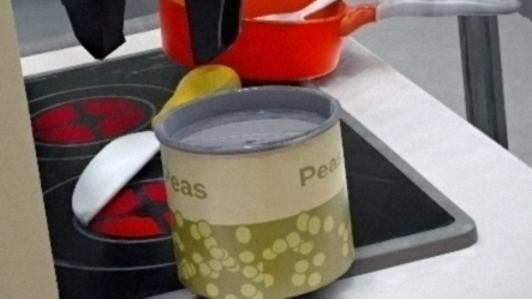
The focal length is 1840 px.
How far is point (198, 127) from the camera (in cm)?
65.3
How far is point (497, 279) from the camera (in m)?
0.63
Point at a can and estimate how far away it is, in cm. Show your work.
Location: (246, 213)
Endpoints: (171, 227), (349, 204)
Size in the image = √((349 − 171)² + (227 − 204)²) = 179 px
Physical size ≈ 6.1 cm
Distance from the camera = focal length × physical size / size in the image = 1840 × 6.1 / 179 = 62.7 cm
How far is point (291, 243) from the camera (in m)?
0.61
